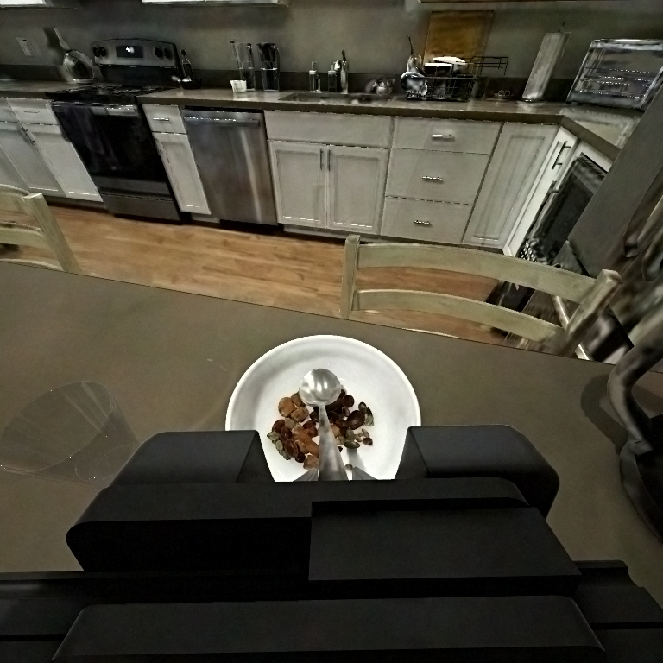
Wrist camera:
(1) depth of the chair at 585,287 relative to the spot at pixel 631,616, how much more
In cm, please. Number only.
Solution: 45.2
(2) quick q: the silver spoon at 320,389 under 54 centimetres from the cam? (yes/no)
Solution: Yes.
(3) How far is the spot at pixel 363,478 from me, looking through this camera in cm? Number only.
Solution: 11.4
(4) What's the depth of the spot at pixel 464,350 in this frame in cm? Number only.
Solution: 38.4
